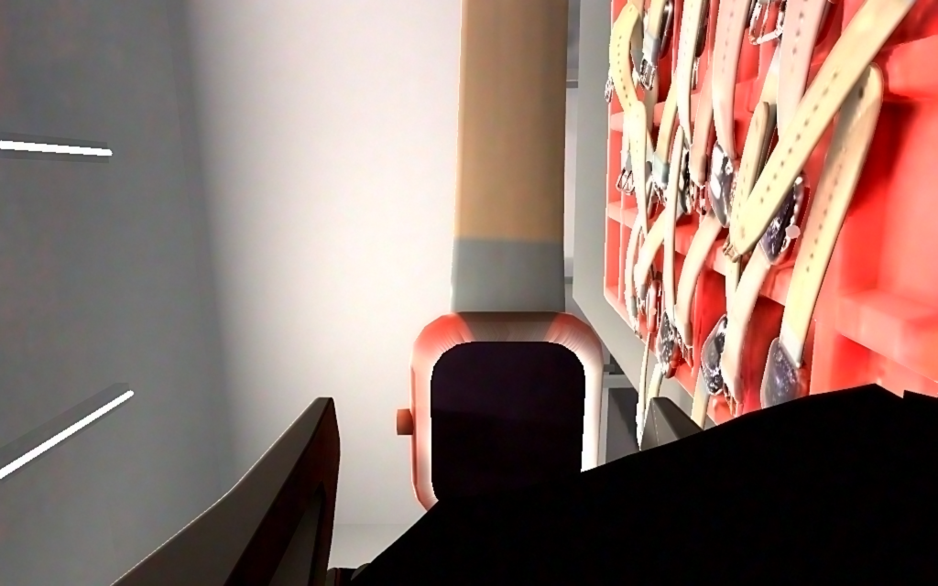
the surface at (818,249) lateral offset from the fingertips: right by 13.0 centimetres
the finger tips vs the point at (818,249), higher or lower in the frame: lower
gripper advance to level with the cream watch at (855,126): 13.9 centimetres
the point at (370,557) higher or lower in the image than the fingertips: lower
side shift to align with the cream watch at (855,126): right by 12.9 centimetres
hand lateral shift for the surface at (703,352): right by 13.3 centimetres
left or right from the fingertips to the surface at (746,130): right
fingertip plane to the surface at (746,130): 27.0 centimetres
